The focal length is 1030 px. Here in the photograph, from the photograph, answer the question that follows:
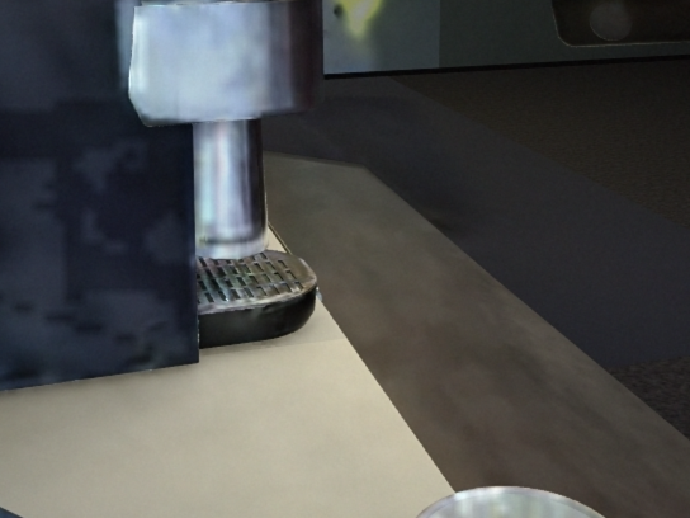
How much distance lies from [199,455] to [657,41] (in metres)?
0.429

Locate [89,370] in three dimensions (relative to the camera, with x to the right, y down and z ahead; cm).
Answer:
(-20.2, 8.8, 81.9)

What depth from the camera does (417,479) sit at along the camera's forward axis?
2.228ft

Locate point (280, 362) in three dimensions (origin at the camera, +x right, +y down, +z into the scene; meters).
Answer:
(-0.053, 0.085, 0.850)

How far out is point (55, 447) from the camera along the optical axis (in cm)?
72.3

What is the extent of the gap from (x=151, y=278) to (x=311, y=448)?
19.7cm

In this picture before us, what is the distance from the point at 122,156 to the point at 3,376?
0.195m

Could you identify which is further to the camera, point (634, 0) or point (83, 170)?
point (83, 170)

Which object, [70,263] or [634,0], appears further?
[70,263]

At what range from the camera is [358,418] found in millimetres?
759

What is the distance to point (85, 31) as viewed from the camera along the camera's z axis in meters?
0.737

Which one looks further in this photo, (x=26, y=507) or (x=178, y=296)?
(x=178, y=296)

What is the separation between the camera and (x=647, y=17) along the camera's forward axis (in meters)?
0.420

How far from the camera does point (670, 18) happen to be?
41.5 centimetres

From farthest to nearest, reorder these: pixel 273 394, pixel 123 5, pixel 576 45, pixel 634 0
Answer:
1. pixel 273 394
2. pixel 123 5
3. pixel 576 45
4. pixel 634 0

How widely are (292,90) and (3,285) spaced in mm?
264

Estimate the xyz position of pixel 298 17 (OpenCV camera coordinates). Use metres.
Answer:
(-0.036, -0.185, 0.791)

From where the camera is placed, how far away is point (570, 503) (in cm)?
44.6

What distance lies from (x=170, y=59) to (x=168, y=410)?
261 mm

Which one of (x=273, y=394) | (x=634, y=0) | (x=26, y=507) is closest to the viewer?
(x=634, y=0)

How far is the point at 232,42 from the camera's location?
30.31 inches

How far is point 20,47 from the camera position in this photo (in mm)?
727

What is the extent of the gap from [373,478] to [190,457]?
0.127 meters
